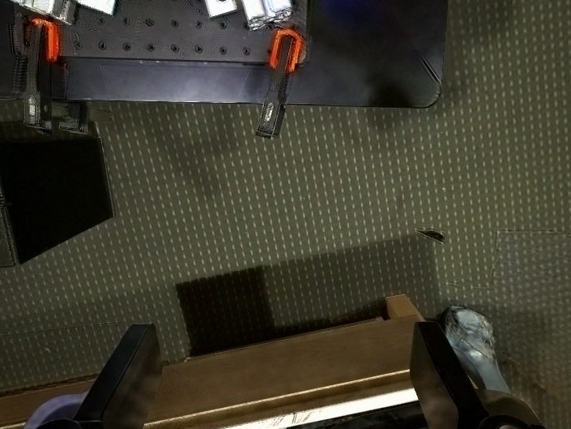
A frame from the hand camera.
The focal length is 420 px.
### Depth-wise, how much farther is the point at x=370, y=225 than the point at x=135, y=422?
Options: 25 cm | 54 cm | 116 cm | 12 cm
116 cm

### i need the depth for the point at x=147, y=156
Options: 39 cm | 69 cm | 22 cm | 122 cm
122 cm

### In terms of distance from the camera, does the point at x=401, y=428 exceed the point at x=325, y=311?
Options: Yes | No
No

